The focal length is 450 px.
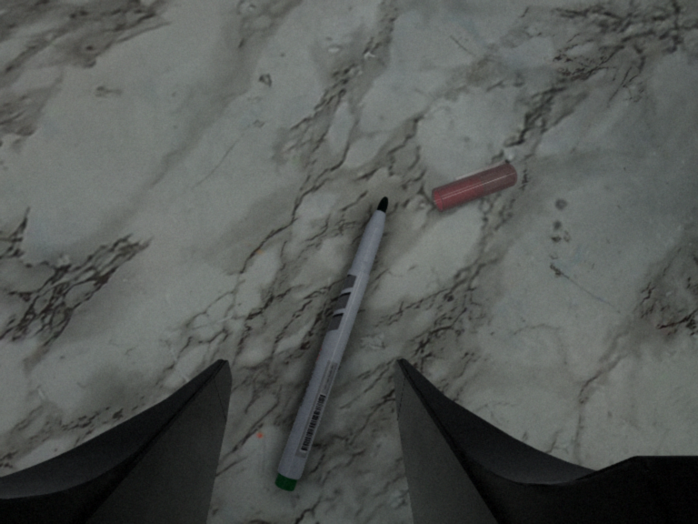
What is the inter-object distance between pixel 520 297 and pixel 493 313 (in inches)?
0.64

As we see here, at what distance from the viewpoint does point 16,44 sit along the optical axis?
231mm

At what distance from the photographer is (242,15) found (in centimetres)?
24.4

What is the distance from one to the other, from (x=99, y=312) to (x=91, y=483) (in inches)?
6.53

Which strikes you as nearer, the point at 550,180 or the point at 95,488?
the point at 95,488

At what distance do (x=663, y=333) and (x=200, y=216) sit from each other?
0.768ft

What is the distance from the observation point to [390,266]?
221mm

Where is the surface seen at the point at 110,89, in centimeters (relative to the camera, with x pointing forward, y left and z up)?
(22.9, 12.1, 8.7)

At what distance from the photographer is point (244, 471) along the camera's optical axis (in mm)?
196

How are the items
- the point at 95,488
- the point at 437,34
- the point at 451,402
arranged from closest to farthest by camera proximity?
the point at 95,488 → the point at 451,402 → the point at 437,34

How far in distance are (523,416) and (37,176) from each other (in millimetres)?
256

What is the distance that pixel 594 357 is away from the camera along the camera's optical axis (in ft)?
0.72

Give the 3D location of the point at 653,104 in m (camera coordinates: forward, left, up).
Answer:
(0.251, -0.168, 0.087)

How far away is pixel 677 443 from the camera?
21.3cm

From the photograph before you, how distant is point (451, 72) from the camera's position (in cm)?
24.6

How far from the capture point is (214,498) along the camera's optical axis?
193 mm

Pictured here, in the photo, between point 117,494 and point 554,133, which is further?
point 554,133
